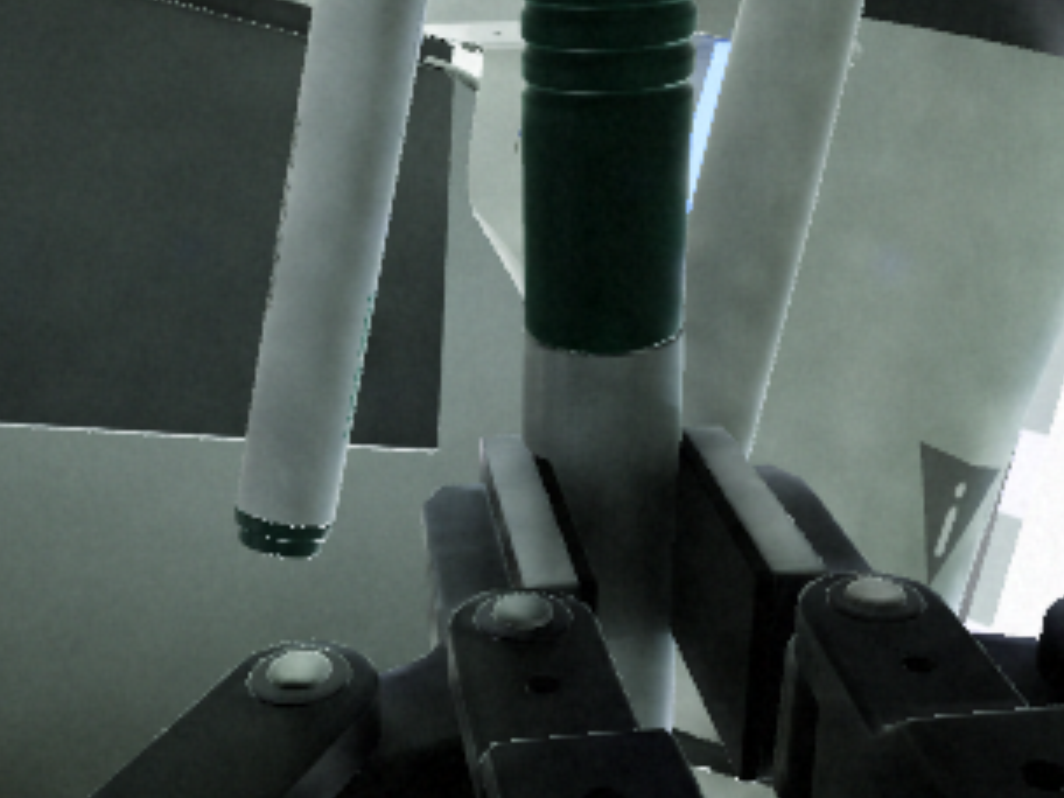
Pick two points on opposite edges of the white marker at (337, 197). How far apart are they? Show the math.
Physical size ≈ 1.7 cm
Opposite edges: (284, 189), (391, 207)
Size in pixels = sqrt((391 - 284)^2 + (207 - 189)^2) = 109 px
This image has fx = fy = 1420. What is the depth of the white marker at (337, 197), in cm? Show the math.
Distance from the camera = focal length * physical size / size in pixels = 1420 * 1.7 / 109 = 22.1 cm
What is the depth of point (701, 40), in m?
0.327
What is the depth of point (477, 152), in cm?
44.4
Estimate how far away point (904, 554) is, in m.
0.357
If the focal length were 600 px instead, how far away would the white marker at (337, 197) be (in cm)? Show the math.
Distance from the camera = focal length * physical size / size in pixels = 600 * 1.7 / 109 = 9.4 cm
